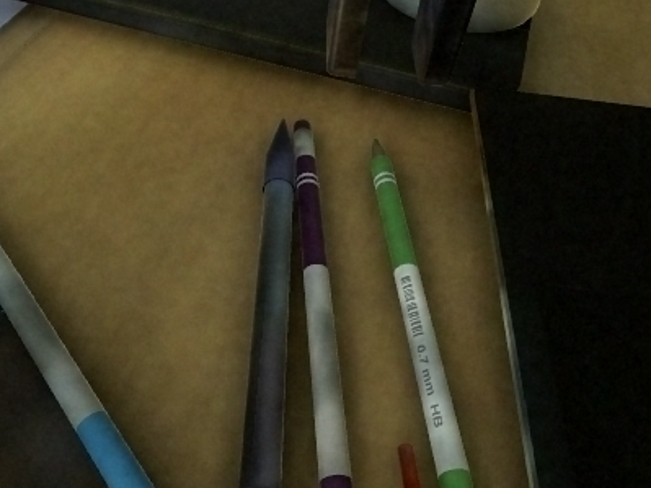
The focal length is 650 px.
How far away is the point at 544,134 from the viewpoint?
0.720 ft

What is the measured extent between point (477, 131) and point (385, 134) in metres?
0.034

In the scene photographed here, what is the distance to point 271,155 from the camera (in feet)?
0.674

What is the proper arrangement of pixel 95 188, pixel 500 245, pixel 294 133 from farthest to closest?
1. pixel 294 133
2. pixel 95 188
3. pixel 500 245

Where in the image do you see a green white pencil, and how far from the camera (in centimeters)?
[416, 320], 16.9 centimeters

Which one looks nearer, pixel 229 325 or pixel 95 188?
pixel 229 325

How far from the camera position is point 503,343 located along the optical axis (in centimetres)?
17.5

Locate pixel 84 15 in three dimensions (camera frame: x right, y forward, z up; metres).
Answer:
(-0.101, 0.269, 0.096)

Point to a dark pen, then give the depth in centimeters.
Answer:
(268, 467), 13.4 centimeters

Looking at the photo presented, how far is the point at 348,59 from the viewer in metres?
0.151

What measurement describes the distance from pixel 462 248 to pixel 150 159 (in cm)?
10.5

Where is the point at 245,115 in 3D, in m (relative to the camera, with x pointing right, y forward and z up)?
(-0.029, 0.235, 0.047)

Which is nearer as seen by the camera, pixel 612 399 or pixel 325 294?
pixel 612 399

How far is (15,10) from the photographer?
1.492 meters

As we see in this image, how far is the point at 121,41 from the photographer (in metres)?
0.262

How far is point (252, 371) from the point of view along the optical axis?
0.496ft

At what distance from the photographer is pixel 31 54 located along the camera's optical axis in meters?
0.248

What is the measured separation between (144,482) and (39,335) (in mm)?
43

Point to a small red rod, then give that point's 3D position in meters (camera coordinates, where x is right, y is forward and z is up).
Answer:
[407,449], at (0.018, 0.146, -0.046)
